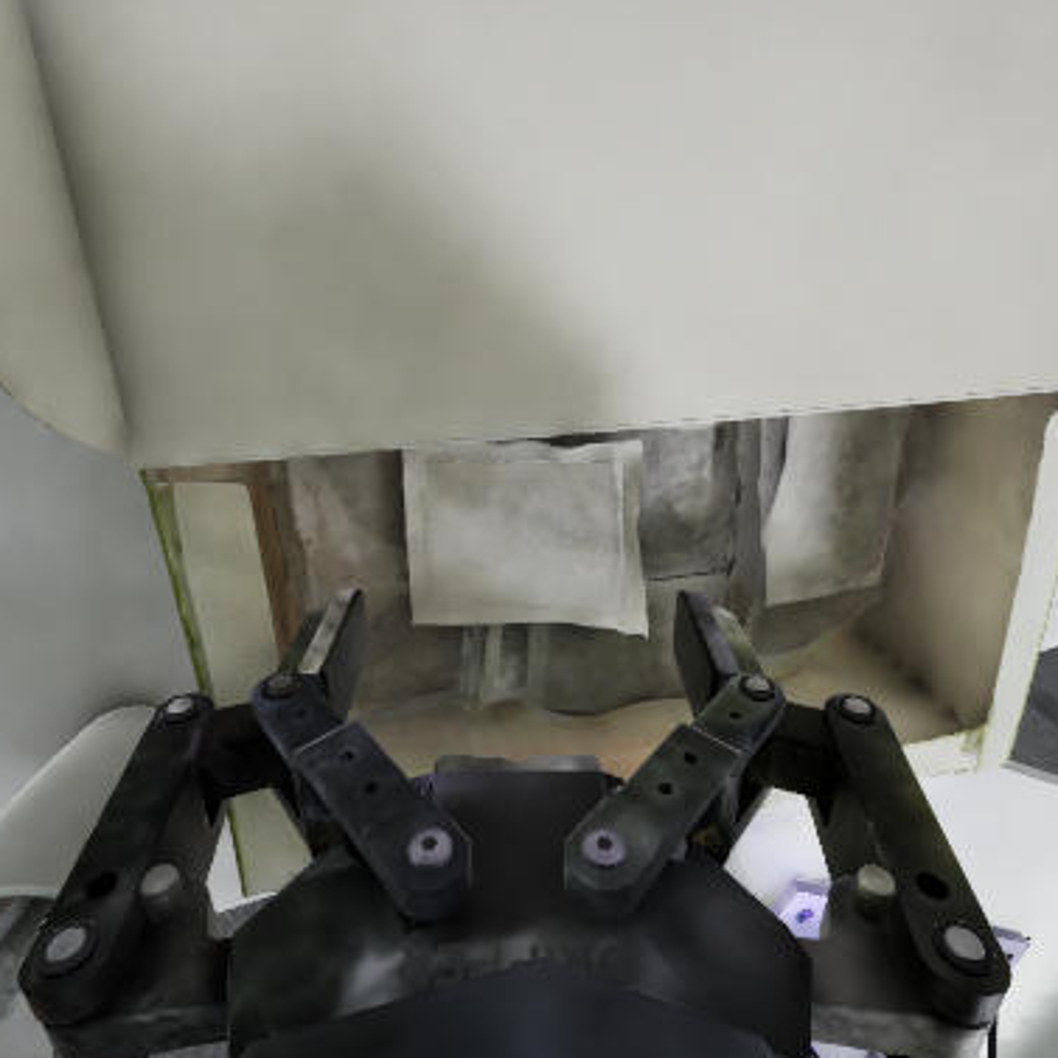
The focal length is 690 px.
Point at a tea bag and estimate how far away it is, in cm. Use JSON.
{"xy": [498, 540], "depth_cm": 21.9}
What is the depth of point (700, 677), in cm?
16.3
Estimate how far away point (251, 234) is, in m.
0.141
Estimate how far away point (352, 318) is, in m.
0.150
